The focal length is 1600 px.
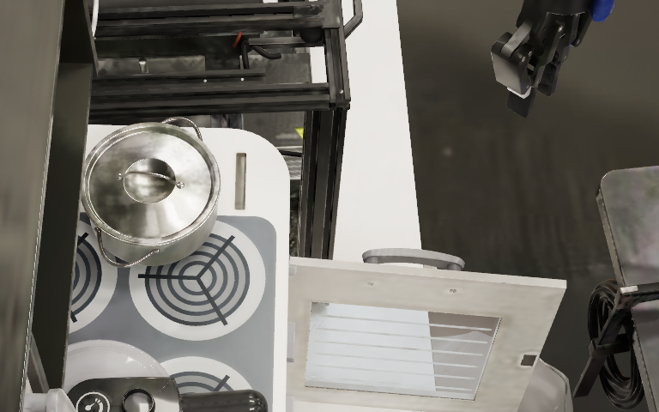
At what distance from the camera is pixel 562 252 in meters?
3.003

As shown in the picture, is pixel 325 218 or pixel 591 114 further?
pixel 591 114

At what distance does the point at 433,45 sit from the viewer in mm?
3217

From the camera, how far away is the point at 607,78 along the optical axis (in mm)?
3197

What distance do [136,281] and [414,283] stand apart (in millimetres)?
286

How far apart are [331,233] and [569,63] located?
1540 mm

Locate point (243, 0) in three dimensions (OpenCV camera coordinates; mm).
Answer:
(-88, -210, 1642)

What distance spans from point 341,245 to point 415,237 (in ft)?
0.311

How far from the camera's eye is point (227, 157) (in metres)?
1.452

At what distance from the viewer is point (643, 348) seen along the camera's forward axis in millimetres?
1727

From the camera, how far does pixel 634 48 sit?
10.614ft

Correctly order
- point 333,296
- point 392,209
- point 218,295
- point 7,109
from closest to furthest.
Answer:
point 7,109 < point 218,295 < point 333,296 < point 392,209

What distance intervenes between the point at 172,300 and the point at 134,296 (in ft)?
0.110

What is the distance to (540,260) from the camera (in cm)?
299.3

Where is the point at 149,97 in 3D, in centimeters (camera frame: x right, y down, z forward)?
(-17.2, -10.4, 153.1)

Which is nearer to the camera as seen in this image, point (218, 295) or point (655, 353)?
point (218, 295)

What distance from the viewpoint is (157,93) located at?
5.015 ft

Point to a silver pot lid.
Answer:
(170, 190)
